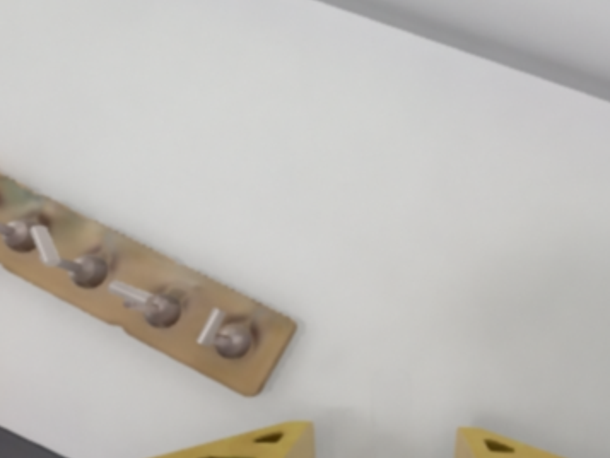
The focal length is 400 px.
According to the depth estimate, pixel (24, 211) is 13.8 cm from the camera.
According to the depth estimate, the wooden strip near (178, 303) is 11.7 cm from the camera.
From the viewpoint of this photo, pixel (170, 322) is 11.4 cm away.
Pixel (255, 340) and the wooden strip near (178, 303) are 2.4 cm apart.
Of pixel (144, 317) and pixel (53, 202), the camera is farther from pixel (53, 202).
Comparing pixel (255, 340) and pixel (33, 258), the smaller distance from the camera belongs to pixel (255, 340).
